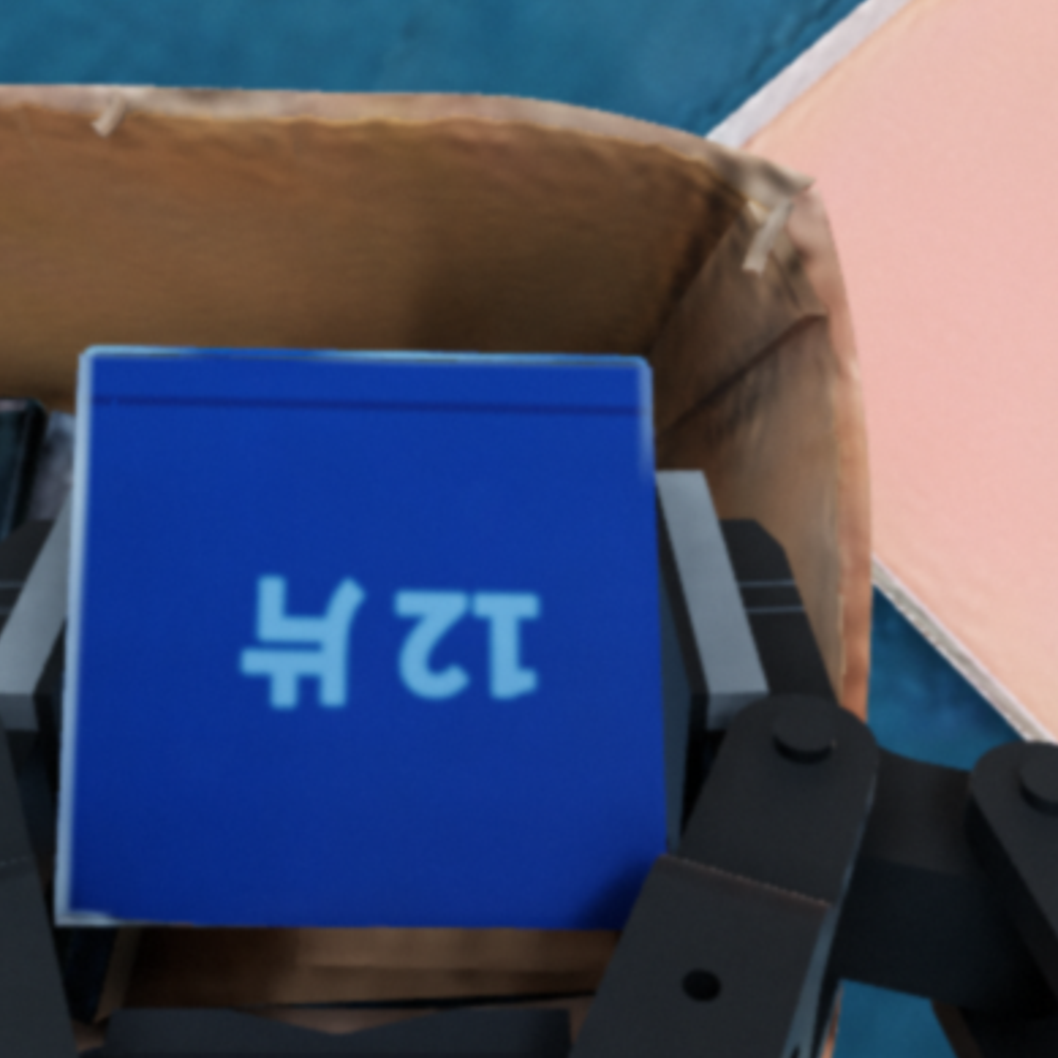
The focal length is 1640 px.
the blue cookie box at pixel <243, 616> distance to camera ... 12.4 cm.
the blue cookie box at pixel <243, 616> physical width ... 4.5 cm.
